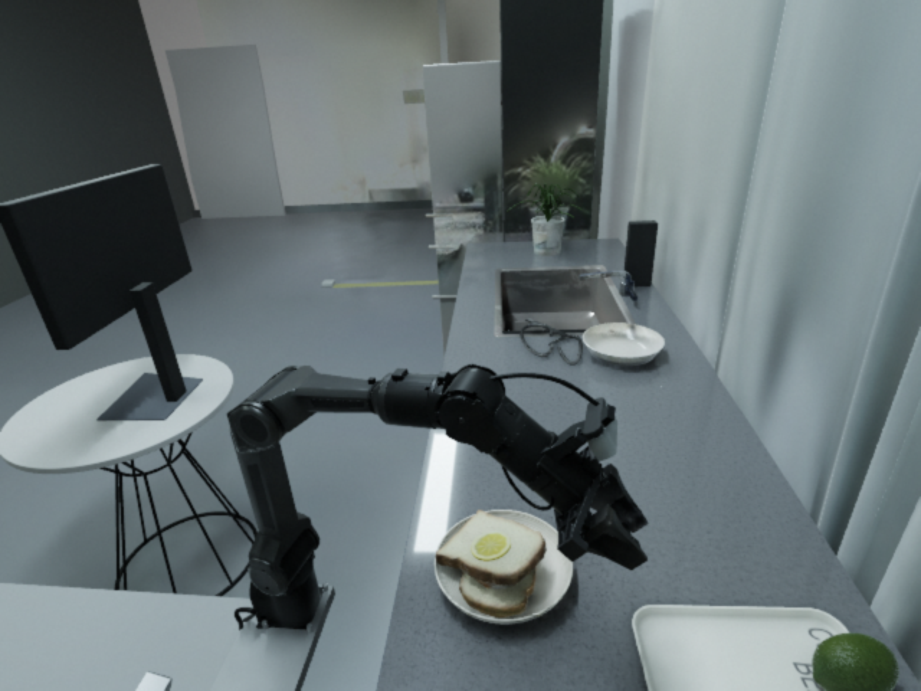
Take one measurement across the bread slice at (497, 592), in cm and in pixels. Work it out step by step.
True span ≈ 9.5 cm
Edges: (461, 595), (532, 591)
Span in the image = sqrt((532 - 461)^2 + (595 - 591)^2) = 71 px
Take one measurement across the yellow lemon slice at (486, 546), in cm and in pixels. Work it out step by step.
True span ≈ 5.8 cm
Edges: (470, 546), (510, 546)
Span in the image = 510 - 470 = 40 px
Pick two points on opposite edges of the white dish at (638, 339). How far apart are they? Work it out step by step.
True span ≈ 19.4 cm
Edges: (584, 344), (664, 344)
Span in the image = 664 - 584 = 80 px
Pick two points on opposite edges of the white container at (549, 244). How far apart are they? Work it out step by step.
True span ≈ 26.6 cm
Edges: (543, 256), (550, 185)
Span in the image = sqrt((550 - 543)^2 + (256 - 185)^2) = 71 px
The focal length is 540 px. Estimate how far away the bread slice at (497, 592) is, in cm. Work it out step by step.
Depth = focal length * true span / span in the image = 540 * 9.5 / 71 = 72.3 cm
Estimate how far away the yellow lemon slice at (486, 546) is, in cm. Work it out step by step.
Depth = focal length * true span / span in the image = 540 * 5.8 / 40 = 78.3 cm
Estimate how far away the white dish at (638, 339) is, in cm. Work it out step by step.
Depth = focal length * true span / span in the image = 540 * 19.4 / 80 = 130.9 cm
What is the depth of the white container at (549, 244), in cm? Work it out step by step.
Depth = focal length * true span / span in the image = 540 * 26.6 / 71 = 202.3 cm
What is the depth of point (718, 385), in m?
1.209
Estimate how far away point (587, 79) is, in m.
2.046
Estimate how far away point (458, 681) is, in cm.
64.6
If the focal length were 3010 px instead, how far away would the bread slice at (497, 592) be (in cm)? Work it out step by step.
Depth = focal length * true span / span in the image = 3010 * 9.5 / 71 = 402.7 cm
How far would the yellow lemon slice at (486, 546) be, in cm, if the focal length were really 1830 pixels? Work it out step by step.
Depth = focal length * true span / span in the image = 1830 * 5.8 / 40 = 265.4 cm
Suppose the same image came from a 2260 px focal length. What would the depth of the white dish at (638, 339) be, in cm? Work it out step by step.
Depth = focal length * true span / span in the image = 2260 * 19.4 / 80 = 548.0 cm
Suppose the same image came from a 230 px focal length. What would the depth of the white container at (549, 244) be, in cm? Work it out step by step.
Depth = focal length * true span / span in the image = 230 * 26.6 / 71 = 86.2 cm
